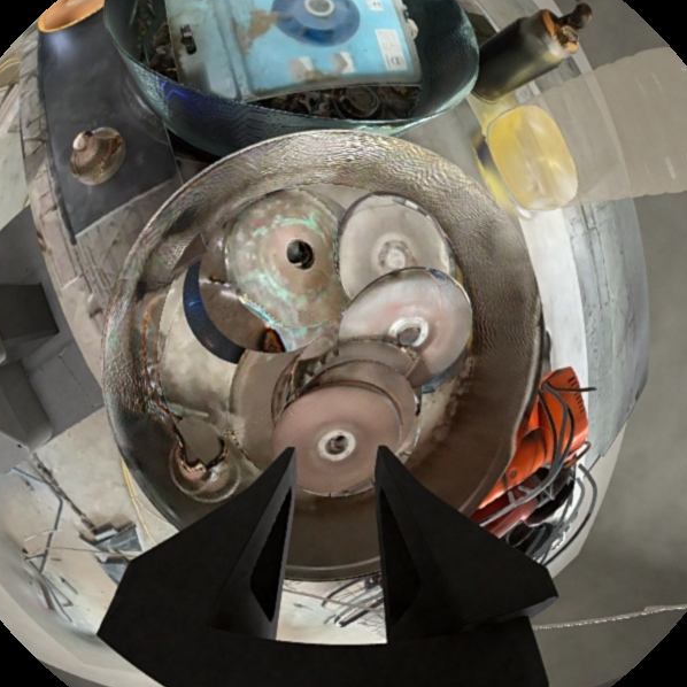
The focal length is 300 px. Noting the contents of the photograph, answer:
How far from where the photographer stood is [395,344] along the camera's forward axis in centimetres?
21.3

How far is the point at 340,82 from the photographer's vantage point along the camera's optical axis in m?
0.179

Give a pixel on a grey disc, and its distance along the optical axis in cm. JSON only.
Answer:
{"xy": [419, 293], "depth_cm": 19.5}

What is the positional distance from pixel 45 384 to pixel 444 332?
764mm

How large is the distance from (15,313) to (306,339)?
55.3cm

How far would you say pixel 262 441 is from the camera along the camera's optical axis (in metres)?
0.227

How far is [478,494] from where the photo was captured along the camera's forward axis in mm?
206

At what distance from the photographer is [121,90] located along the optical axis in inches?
5.14

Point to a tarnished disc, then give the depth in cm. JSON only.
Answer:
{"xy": [299, 306], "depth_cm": 20.4}

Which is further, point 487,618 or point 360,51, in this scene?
point 360,51

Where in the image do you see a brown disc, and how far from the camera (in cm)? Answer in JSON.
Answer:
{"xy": [396, 394], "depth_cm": 22.9}

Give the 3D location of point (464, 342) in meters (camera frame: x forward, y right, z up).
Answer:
(0.225, 0.095, 0.000)

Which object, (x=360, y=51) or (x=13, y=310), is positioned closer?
(x=360, y=51)

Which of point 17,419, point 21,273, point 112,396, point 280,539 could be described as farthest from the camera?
point 21,273

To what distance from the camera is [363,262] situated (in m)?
0.196

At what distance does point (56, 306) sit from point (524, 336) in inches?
30.42

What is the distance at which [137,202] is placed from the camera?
6.23 inches

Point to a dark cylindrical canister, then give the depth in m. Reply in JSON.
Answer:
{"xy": [526, 61], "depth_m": 0.153}

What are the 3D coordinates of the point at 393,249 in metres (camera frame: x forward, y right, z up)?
(0.208, 0.036, 0.067)

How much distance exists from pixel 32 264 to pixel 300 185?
65.7 cm

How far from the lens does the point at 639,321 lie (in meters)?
0.441
